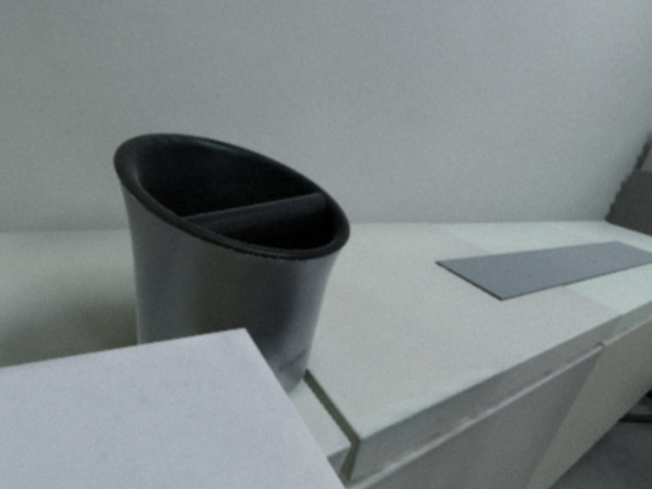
Seen from the camera, the container @ (249, 187) lies at a depth of 33.7 cm.
The container @ (249, 187) and the point at (367, 34) are 45.0 cm apart.
Of the point at (523, 101) and the point at (272, 307), the camera is farther from the point at (523, 101).
The estimated depth of the point at (512, 4) from the camera is 77.5 cm.
